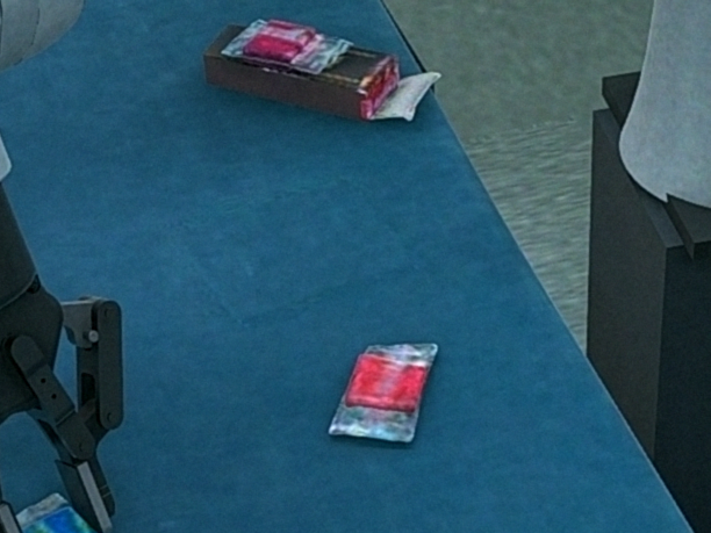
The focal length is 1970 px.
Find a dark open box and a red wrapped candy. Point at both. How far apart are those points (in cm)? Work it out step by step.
Dark open box: at (363, 76), depth ≈ 117.0 cm
Red wrapped candy: at (381, 368), depth ≈ 98.7 cm
Offset in the image plane ≈ 18.1 cm
Depth offset = 117.0 - 98.7 = 18.3 cm
Total distance = √(offset in the image plane² + depth offset²) = √(18.1² + 18.3²) = 25.7 cm
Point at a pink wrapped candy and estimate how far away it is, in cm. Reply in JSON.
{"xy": [301, 43], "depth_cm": 118.5}
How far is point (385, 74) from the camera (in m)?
1.17
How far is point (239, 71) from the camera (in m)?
1.20
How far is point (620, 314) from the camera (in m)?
1.18
